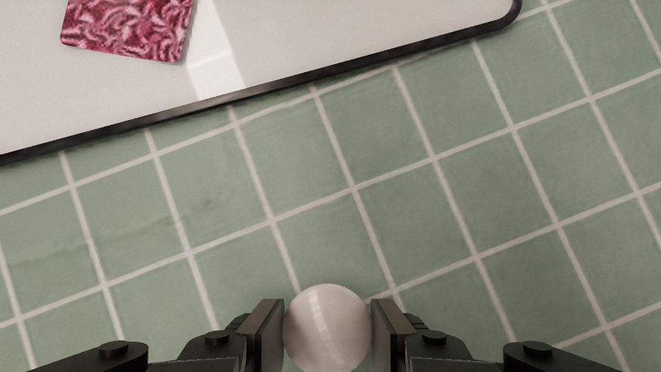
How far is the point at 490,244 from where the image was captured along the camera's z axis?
0.150 meters

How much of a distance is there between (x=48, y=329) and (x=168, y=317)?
51 millimetres

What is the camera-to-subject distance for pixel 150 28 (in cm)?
15.5

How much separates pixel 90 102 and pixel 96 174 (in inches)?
1.26

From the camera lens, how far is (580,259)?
150mm

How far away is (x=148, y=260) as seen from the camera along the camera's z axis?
15.0cm

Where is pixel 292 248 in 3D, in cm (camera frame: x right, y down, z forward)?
(-1.7, 2.7, 15.0)

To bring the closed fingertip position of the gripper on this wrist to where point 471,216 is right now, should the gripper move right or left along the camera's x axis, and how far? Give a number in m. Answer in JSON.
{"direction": "right", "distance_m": 0.063}

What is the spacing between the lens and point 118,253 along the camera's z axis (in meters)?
0.150

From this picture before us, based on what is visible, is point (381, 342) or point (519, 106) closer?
point (381, 342)

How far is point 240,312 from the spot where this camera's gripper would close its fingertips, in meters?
0.055

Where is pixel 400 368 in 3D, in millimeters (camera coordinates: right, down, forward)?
(15, 40, 76)

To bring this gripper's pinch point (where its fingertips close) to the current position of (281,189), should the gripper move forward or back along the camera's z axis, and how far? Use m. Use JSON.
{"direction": "forward", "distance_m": 0.044}

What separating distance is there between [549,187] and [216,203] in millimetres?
147

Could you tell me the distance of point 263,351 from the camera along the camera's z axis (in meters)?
0.082

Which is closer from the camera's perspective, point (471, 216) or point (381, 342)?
point (381, 342)

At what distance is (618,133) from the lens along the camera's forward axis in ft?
0.507

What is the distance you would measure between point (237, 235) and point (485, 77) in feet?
0.434

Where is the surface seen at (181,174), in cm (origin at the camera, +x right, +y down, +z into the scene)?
(-6.6, -0.5, 15.3)

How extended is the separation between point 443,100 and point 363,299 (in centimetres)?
9.5

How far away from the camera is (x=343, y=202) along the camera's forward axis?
0.152 metres

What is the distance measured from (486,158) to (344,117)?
0.216 ft

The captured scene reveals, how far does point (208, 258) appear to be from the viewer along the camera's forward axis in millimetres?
150

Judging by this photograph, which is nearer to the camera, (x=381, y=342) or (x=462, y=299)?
(x=381, y=342)

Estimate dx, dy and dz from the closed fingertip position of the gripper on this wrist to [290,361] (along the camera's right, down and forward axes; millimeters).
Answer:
(-16, 27, 37)
